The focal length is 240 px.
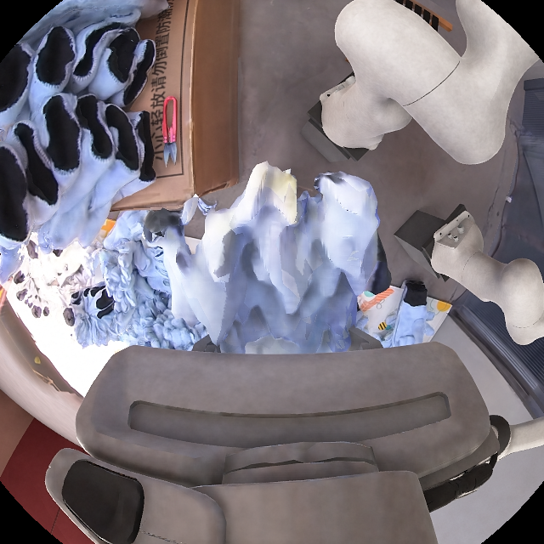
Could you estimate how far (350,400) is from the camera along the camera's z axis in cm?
8.6

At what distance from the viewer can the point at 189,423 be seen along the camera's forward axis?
0.255ft

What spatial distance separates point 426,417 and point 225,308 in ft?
0.352

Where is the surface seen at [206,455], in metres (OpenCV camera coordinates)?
(-0.022, 0.062, 0.061)

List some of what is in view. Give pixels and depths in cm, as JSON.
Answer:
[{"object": "light blue glove", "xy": [246, 300], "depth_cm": 12.9}, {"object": "red thread snips", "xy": [170, 147], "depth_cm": 27.6}]

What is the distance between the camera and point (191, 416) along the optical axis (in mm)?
81

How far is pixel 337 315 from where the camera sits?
13.2 centimetres

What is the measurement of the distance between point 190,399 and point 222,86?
20.99 inches

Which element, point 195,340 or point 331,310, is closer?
point 331,310

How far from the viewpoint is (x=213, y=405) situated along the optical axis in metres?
0.085

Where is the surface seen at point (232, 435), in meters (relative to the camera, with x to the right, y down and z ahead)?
(-0.015, 0.063, 0.075)

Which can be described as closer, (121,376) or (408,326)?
(121,376)

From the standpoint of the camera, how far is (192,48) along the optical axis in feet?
0.702

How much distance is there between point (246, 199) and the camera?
0.102 m

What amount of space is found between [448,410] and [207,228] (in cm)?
14.7

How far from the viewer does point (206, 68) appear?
274 millimetres

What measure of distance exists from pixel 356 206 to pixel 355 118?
13.61 inches

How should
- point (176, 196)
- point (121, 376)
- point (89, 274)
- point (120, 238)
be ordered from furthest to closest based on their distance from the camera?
1. point (89, 274)
2. point (120, 238)
3. point (176, 196)
4. point (121, 376)
